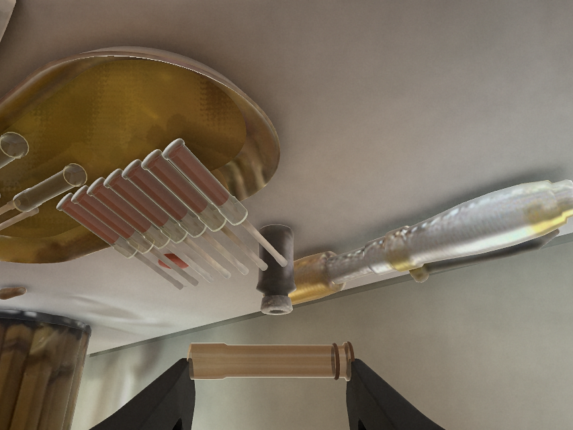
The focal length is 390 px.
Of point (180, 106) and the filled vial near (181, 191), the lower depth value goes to point (180, 106).
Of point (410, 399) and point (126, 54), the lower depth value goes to point (126, 54).
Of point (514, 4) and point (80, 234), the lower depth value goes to point (514, 4).
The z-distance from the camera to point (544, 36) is 0.116m.
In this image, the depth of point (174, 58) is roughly 0.105m.
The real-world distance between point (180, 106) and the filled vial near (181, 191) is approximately 0.037m.
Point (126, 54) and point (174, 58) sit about 0.012m from each other.
